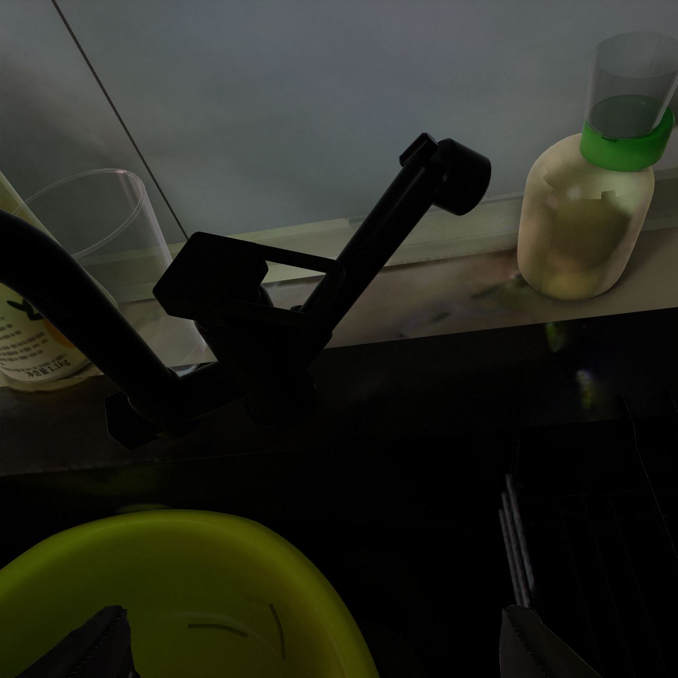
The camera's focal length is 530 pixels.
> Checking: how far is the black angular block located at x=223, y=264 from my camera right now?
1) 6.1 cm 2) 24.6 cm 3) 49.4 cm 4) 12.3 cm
2
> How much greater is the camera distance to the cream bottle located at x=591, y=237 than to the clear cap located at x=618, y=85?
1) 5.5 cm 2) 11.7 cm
1
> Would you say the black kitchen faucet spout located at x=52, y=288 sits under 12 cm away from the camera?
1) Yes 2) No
2
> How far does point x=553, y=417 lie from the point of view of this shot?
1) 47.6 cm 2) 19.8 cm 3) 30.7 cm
3
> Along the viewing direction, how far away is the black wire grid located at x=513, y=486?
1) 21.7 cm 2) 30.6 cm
2
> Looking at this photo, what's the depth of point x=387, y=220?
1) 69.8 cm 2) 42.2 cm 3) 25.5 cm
3
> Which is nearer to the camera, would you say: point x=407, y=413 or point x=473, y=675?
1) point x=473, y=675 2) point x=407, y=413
2
